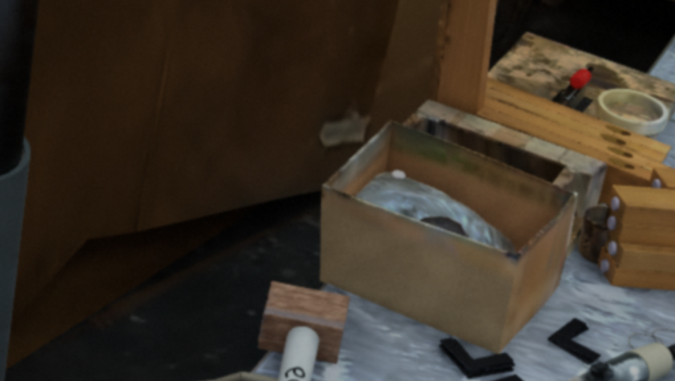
Work out which of the small brown cup located at x=597, y=239 and point x=337, y=150 is closer to the camera.
A. the small brown cup located at x=597, y=239
B. point x=337, y=150
=> A
If you measured from the camera, would point x=308, y=72 or point x=28, y=288 be closer?
A. point x=308, y=72
B. point x=28, y=288
=> B
Which of these two is further from the camera: point x=13, y=355, point x=11, y=97?
A. point x=11, y=97
B. point x=13, y=355
=> B
what depth is point x=265, y=158 at
A. 4.0 meters
B. 7.5 meters
=> A
Camera-to-point x=169, y=21 range?
A. 1.8 meters
B. 13.4 meters
C. 6.9 meters
D. 3.5 meters
=> D
What's the length of the vector from point x=337, y=150 to point x=11, y=97?
A. 1.1 meters
B. 1.7 meters
=> B
